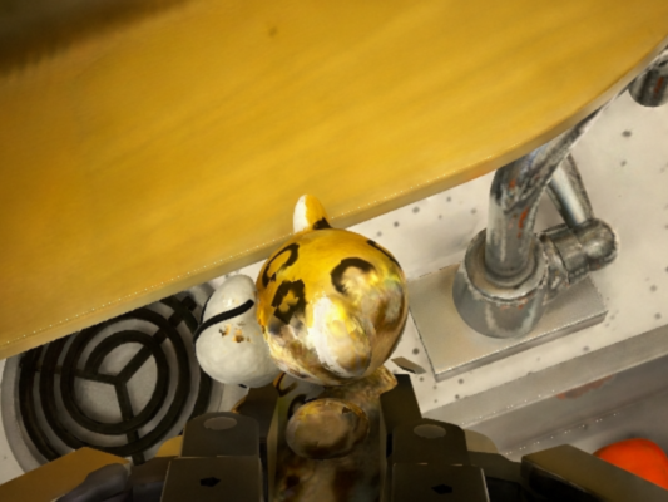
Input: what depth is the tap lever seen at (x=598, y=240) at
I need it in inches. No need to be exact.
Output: The z-distance from the camera to the tap lever seen at (x=598, y=240) is 16 inches.
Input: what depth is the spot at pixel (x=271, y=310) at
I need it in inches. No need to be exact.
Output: The z-distance from the camera to the spot at pixel (x=271, y=310) is 6 inches.
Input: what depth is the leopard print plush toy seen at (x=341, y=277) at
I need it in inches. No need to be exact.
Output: The z-distance from the camera to the leopard print plush toy seen at (x=341, y=277) is 6 inches.
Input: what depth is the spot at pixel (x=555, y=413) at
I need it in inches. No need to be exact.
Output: The z-distance from the camera to the spot at pixel (x=555, y=413) is 18 inches.
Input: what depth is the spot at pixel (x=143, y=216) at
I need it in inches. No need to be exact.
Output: The z-distance from the camera to the spot at pixel (x=143, y=216) is 9 inches.
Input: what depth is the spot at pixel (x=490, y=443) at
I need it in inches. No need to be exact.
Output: The z-distance from the camera to the spot at pixel (x=490, y=443) is 6 inches.
